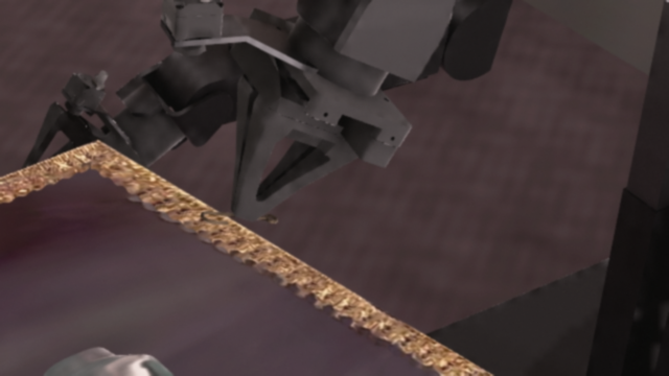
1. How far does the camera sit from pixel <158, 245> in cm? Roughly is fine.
93
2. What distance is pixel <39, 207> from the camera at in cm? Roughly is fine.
95
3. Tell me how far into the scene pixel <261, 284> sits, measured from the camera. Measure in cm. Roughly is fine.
90
